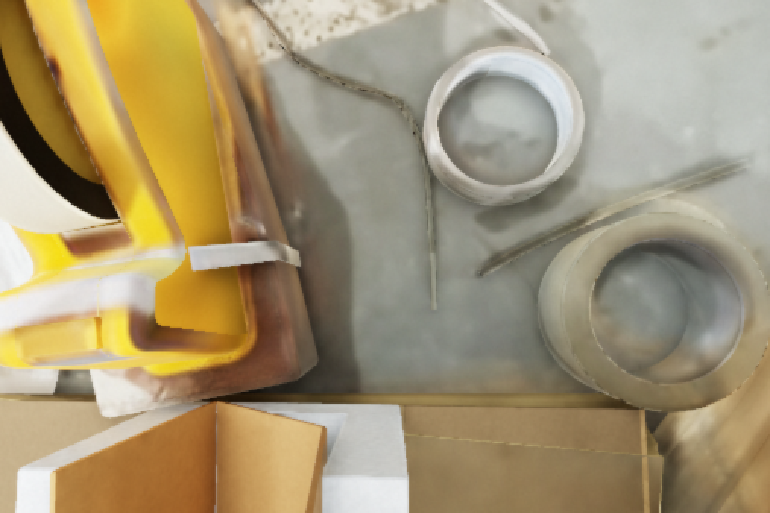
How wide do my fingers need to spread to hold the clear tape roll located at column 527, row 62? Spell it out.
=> Ninety-three millimetres
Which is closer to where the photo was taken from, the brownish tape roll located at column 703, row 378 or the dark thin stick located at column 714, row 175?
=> The brownish tape roll
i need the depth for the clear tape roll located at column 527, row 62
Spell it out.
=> Two hundred ninety-nine millimetres
